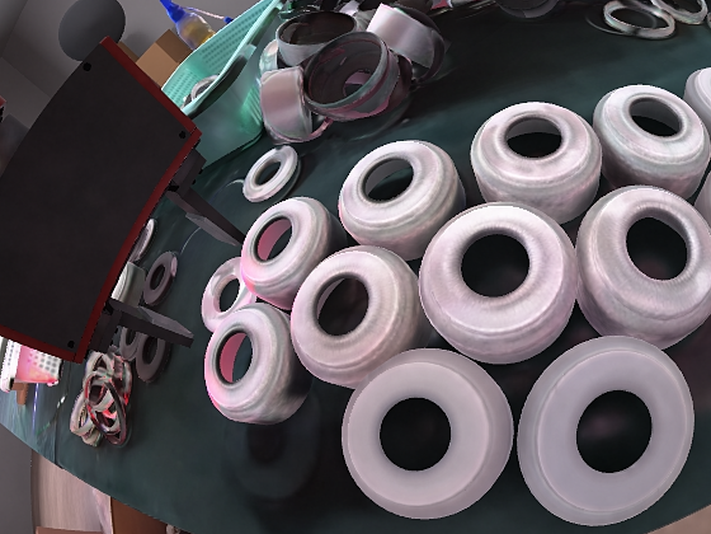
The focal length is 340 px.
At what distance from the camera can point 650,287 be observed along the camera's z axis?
86 millimetres

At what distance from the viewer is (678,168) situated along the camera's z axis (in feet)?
0.315

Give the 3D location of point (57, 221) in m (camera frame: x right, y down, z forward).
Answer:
(-0.141, -0.021, 0.115)

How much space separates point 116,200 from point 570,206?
22.0 centimetres

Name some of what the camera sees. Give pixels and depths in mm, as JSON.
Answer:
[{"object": "sleeve", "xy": [618, 308], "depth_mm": 94}]

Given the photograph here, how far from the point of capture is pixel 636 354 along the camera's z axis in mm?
81

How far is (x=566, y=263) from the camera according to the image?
0.110 metres

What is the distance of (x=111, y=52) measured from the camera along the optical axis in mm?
110

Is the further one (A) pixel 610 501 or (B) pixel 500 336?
(B) pixel 500 336

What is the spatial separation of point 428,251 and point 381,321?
0.122 ft

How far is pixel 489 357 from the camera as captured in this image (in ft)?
0.396

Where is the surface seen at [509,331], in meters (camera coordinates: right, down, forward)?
(0.055, 0.023, 0.109)

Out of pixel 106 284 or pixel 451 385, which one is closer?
pixel 451 385

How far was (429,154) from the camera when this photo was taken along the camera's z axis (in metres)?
0.162

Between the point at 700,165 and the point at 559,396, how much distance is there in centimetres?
12.6

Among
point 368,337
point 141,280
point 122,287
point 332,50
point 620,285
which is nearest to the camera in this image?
point 620,285

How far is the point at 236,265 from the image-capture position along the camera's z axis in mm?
238

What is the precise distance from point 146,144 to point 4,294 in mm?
106
